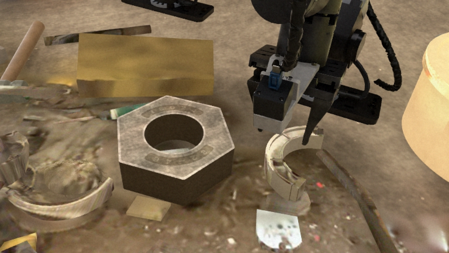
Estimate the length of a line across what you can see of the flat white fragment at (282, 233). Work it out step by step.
True span ~ 4.8 cm
Endpoints: (256, 228), (301, 237)
Span in pixels = sqrt((301 - 256)**2 + (237 - 228)**2) = 46 px
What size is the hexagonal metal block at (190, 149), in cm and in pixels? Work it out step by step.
True span ~ 12.9 cm
Endpoints: (118, 153), (234, 148)
Span in pixels = sqrt((234 - 118)**2 + (153 - 148)**2) = 116 px
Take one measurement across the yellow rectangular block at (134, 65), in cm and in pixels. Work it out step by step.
True span ~ 20.8 cm
Endpoints: (77, 65), (213, 65)
Span in pixels = 213 - 77 = 136 px
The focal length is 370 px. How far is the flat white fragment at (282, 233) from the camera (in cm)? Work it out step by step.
Distance from the camera = focal length * true span / span in pixels = 370 * 4.8 / 46 = 38.6 cm
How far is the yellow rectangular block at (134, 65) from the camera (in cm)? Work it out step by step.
Distance from the camera = focal length * true span / span in pixels = 370 * 20.8 / 136 = 56.6 cm
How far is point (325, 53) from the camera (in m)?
0.395
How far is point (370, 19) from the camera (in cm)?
51.1
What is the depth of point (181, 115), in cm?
46.8
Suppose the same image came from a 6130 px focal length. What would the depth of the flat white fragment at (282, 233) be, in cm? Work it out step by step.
Distance from the camera = focal length * true span / span in pixels = 6130 * 4.8 / 46 = 639.7 cm
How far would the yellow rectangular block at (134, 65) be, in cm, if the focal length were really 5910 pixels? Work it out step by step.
Distance from the camera = focal length * true span / span in pixels = 5910 * 20.8 / 136 = 903.9 cm
